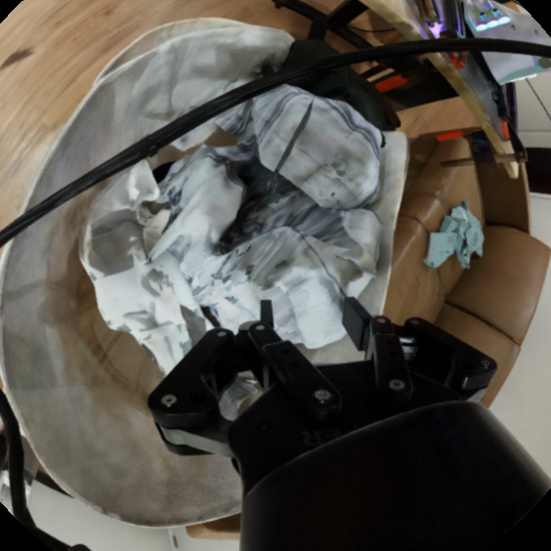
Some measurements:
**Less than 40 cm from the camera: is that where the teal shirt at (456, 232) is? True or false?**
False

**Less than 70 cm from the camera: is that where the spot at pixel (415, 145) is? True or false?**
False

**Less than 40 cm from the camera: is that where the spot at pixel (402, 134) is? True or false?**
True

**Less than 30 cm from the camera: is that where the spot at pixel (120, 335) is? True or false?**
False

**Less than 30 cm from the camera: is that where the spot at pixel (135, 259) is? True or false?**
True

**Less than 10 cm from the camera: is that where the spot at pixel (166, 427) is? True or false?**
True

